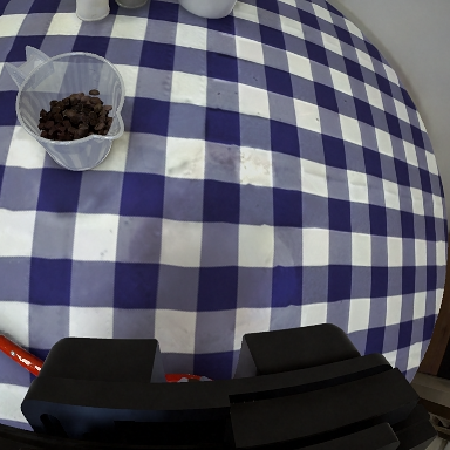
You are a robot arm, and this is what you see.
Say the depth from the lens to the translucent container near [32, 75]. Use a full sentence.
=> From the viewpoint of this photo, the translucent container near [32, 75] is 18.2 cm away.
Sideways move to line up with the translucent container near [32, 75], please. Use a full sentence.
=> With respect to the gripper tips, the lateral displacement of the translucent container near [32, 75] is 12.0 cm to the left.
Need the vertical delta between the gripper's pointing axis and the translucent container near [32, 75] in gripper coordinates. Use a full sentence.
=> In the gripper's frame, the translucent container near [32, 75]'s up/down displacement from the approach line is 18.0 cm up.
